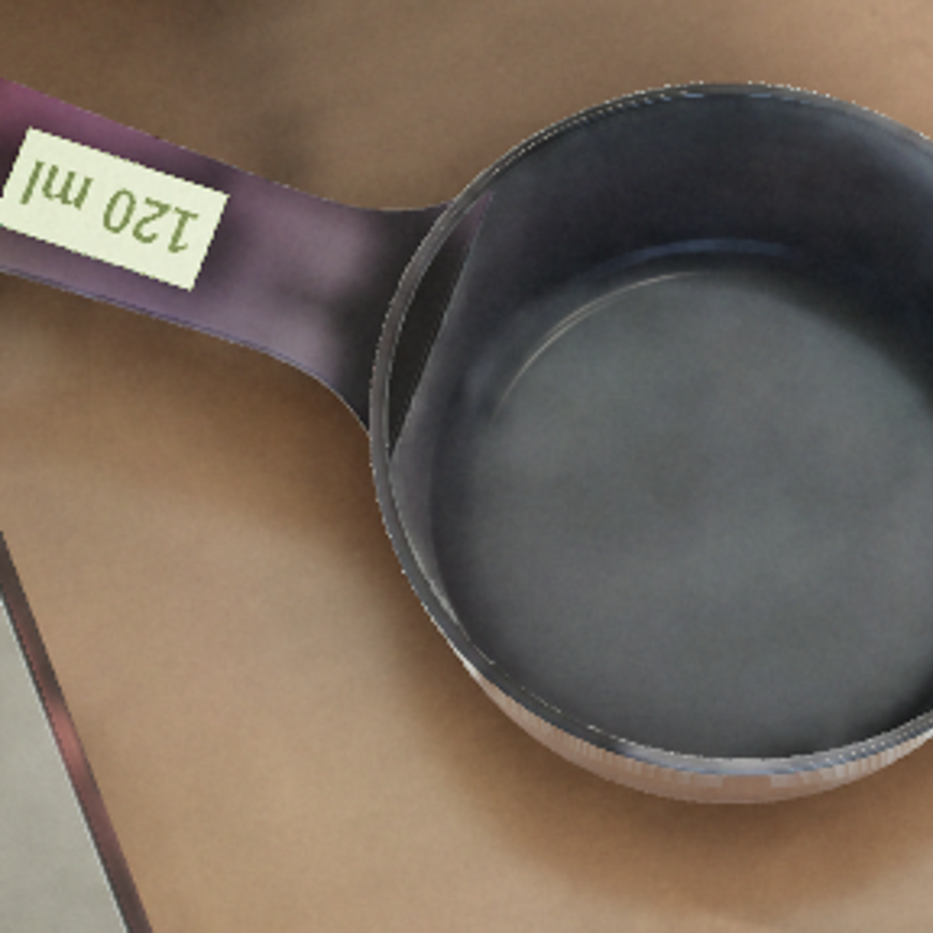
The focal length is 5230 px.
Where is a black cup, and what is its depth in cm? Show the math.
Location: (847, 526)
Edge pixels: (551, 750), (554, 123)
Span in pixels = sqrt((554 - 551)^2 + (750 - 123)^2) = 627 px
Actual span: about 7.2 cm
Depth = focal length * actual span / span in pixels = 5230 * 7.2 / 627 = 60.1 cm
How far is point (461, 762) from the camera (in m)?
0.619
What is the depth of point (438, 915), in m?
0.613
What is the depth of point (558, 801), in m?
0.618
